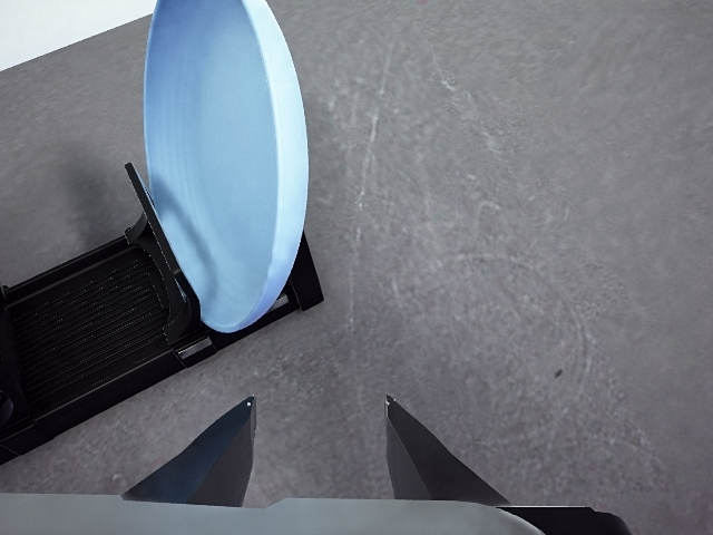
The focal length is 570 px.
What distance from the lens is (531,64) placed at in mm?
489

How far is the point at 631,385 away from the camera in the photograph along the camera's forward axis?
319 mm

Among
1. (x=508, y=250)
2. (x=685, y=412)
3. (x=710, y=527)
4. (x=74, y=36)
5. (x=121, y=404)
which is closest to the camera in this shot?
(x=710, y=527)

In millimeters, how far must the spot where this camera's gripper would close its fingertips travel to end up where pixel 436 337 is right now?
184

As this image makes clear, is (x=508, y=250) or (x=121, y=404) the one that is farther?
(x=508, y=250)

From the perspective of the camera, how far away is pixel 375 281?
37.6 centimetres

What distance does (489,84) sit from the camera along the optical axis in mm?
479

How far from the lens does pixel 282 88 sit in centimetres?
23.3

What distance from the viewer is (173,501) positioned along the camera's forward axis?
0.12 metres

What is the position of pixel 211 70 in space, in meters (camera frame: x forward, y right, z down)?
(0.342, -0.088, -0.119)

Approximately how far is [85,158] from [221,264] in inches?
8.04

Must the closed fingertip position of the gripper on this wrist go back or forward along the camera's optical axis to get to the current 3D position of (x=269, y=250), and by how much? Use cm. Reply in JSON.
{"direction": "forward", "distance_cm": 13.7}

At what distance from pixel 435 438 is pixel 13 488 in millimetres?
290

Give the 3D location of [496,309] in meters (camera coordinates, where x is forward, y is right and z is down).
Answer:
(0.355, 0.087, 0.026)

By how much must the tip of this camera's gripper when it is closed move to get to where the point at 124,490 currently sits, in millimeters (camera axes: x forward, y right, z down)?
(139, -119, 81)

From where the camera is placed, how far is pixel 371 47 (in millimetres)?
527

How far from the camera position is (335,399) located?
0.33 metres

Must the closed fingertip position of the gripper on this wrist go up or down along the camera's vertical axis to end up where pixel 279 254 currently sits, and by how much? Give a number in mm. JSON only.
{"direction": "up", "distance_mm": 49}

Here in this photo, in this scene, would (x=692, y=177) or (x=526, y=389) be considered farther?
(x=692, y=177)

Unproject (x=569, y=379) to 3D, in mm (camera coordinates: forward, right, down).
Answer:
(324, 121, 64)

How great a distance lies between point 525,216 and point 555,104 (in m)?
0.12

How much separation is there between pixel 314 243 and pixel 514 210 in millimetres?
142

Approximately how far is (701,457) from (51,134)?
541 millimetres

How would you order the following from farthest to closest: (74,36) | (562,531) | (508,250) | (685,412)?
(74,36), (508,250), (685,412), (562,531)

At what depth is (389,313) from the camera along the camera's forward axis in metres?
0.36

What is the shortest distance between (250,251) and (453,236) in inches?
5.62

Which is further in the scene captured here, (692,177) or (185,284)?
(692,177)
